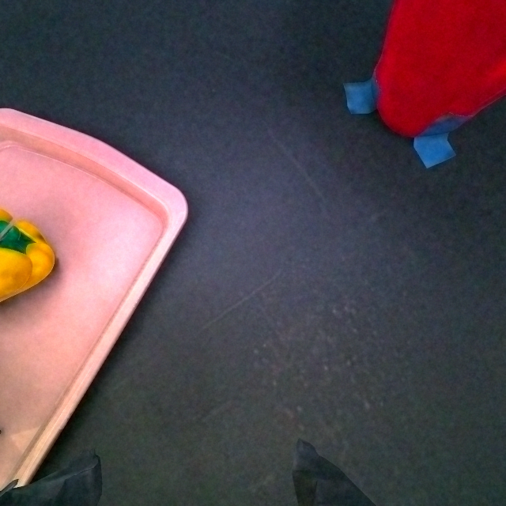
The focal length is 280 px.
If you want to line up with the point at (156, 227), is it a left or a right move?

left

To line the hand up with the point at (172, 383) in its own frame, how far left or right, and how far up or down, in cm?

left by 2.8, down by 3.0

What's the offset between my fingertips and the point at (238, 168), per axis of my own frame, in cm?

right by 0.5, up by 8.4, forward by 12.8

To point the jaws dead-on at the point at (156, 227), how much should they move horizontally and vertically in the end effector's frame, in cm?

left by 4.3, up by 4.8

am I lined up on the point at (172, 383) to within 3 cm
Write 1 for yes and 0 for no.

0

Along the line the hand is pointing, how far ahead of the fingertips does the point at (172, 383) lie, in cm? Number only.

6.7

